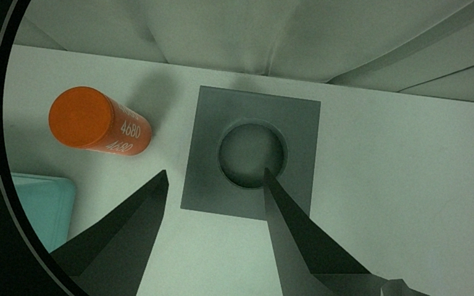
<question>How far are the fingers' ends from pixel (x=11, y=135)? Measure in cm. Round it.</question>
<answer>The gap is 27 centimeters.</answer>
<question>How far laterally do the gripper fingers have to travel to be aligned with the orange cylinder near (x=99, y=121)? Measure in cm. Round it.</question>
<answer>Best guess: 9 centimeters left.</answer>
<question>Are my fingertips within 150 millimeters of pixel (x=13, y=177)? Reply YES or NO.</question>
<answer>NO.</answer>
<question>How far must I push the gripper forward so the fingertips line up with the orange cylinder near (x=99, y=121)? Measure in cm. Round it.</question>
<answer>6 centimeters.</answer>
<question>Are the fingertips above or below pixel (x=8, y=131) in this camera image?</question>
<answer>In the camera image, the fingertips are below pixel (x=8, y=131).</answer>
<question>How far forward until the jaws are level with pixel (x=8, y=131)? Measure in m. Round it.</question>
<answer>It's 0.13 meters.</answer>
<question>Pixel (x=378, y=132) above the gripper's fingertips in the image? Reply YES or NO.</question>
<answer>YES.</answer>
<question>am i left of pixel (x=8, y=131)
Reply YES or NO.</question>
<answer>NO.</answer>
